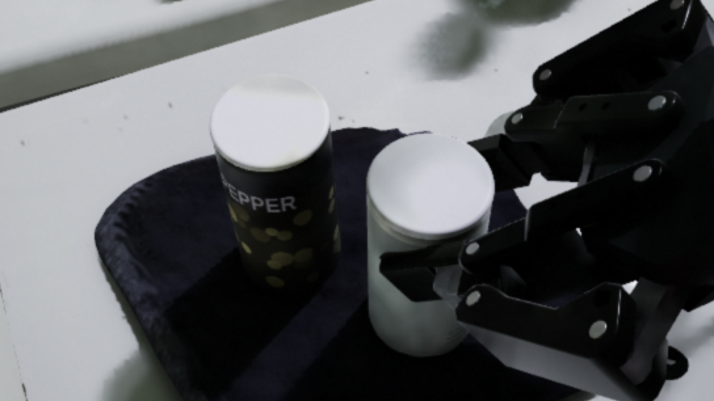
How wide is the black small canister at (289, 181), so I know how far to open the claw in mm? 40
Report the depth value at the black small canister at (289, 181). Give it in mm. 358
